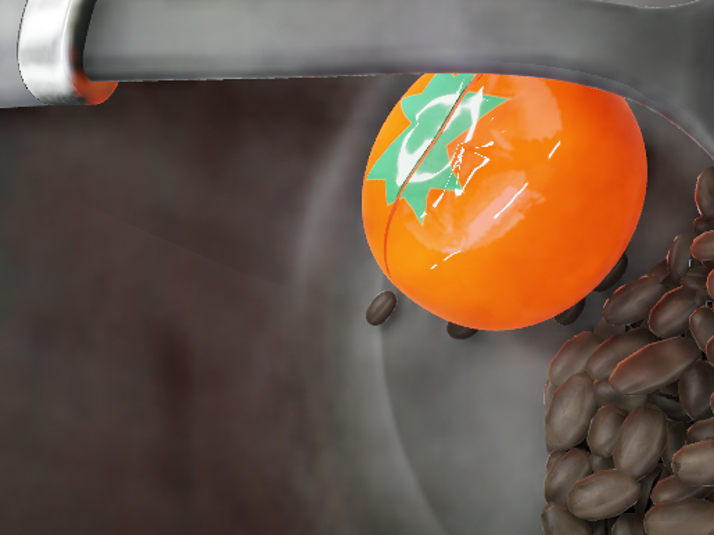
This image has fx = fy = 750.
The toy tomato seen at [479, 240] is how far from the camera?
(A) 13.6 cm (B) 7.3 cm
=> A
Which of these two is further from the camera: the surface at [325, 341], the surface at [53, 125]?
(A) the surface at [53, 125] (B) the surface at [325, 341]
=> B
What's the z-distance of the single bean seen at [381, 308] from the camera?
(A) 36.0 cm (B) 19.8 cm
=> B
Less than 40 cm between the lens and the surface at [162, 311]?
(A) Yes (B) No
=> A
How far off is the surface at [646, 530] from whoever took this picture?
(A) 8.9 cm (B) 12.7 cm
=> B
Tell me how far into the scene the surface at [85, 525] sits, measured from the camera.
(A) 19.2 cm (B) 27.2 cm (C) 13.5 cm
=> C
